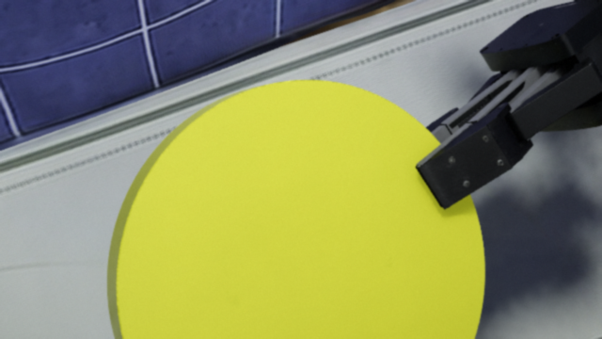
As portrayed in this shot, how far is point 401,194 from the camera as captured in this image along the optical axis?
56.1cm

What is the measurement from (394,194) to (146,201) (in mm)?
127

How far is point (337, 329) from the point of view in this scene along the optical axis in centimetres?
54.7

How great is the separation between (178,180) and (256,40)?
339 millimetres

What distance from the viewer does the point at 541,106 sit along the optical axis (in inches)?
22.18

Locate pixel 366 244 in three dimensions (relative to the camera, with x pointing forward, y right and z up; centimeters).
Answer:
(55.3, 3.2, -3.7)

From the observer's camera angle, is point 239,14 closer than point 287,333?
No

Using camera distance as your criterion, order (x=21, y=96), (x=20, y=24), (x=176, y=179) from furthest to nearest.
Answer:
(x=21, y=96)
(x=20, y=24)
(x=176, y=179)

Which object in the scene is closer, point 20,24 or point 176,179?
point 176,179

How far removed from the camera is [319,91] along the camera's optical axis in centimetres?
54.4

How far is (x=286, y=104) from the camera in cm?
53.7

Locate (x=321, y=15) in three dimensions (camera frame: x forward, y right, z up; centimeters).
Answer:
(84.7, 1.5, 11.7)

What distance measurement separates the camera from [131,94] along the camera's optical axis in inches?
32.18

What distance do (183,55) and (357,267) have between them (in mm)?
304

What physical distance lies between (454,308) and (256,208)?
0.120 metres

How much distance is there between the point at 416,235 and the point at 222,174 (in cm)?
10.7

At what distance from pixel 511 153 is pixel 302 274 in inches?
4.79

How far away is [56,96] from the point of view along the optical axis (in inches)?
30.79

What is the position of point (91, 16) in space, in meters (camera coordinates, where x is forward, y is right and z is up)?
(0.705, -0.132, 0.096)

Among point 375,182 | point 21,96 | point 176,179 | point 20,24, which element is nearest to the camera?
point 176,179

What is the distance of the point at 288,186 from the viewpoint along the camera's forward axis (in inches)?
21.17

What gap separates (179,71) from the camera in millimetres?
818
